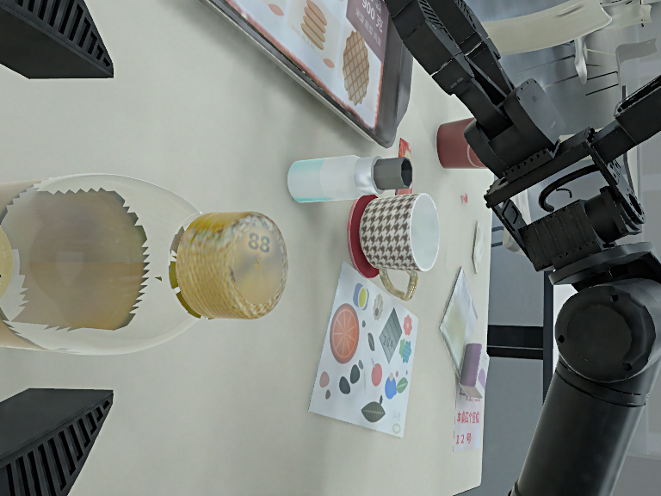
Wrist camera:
**Question:** Find the distance between the small bottle seen at (x=381, y=171) and the surface at (x=409, y=246). Say it as you would aloud.
**Answer:** one hundred twenty-three millimetres

**Question:** Find the distance between the notice seen at (x=470, y=431) and the flat square packet seen at (x=461, y=319). Say it as you would aloud.
**Answer:** one hundred ninety-one millimetres

**Question:** Find the distance between the dark gray serving tray seen at (x=398, y=73) and the surface at (x=539, y=21). Say it as you would aloud.
**Answer:** one thousand two hundred eighty-three millimetres

